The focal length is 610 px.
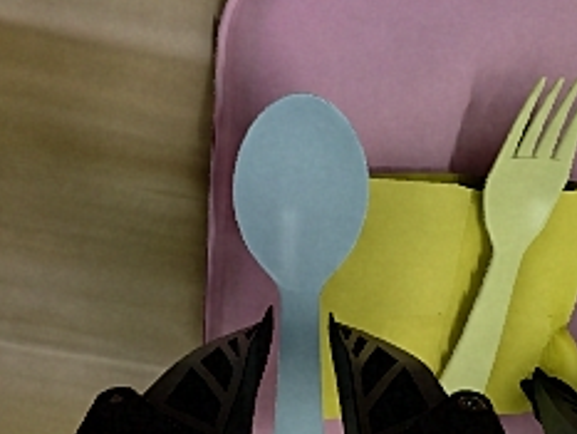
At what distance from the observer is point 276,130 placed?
0.145m

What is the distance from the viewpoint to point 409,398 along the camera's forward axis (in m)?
0.139

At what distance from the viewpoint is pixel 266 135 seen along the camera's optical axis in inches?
5.71

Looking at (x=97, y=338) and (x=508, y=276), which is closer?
(x=508, y=276)

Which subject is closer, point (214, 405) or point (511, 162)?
point (214, 405)

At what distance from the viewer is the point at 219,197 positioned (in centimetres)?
20.7

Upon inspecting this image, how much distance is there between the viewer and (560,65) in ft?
0.629

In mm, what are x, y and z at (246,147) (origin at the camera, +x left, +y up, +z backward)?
(10, 17, -145)

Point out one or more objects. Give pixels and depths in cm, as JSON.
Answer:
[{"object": "light blue plastic spoon", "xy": [308, 177], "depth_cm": 15.5}, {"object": "yellow plastic fork", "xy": [521, 207], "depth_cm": 19.5}]

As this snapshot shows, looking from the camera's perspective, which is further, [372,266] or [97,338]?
[97,338]

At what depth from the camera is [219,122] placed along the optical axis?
0.629ft

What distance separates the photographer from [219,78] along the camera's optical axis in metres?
0.184

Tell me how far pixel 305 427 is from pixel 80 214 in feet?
0.361

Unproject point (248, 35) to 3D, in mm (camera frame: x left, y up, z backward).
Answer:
(12, 57, -189)

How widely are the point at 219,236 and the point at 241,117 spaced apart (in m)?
0.043

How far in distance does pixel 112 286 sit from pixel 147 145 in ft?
0.207

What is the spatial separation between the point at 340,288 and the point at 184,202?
0.064 m

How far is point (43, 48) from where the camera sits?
7.75 inches
